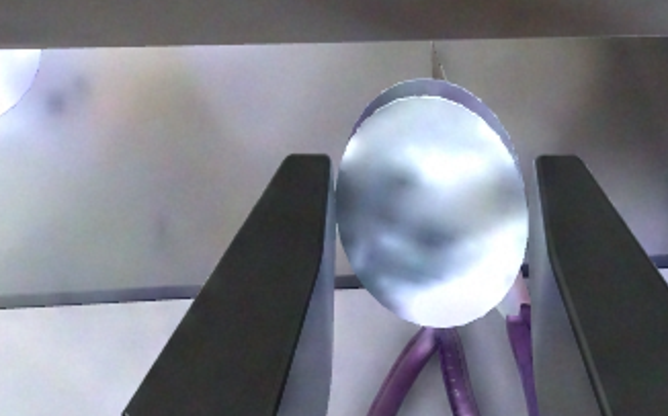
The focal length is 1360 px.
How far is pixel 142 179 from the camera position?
1.496 feet

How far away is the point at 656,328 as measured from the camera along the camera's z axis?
101 mm

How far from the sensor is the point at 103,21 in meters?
0.292

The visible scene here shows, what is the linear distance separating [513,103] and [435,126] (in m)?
0.339

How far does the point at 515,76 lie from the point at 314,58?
0.224 ft

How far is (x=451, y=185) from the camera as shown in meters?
0.122

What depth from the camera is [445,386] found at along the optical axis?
1.422ft

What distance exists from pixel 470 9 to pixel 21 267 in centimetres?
22.2

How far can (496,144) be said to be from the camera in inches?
4.75

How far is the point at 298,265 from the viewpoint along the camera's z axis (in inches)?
4.28

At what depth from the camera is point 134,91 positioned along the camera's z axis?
1.513ft

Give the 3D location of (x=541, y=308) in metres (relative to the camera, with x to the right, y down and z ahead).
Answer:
(0.018, 0.008, 0.115)

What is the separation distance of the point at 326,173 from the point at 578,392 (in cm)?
3.0

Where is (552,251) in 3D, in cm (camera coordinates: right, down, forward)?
(1.8, 0.3, 10.9)
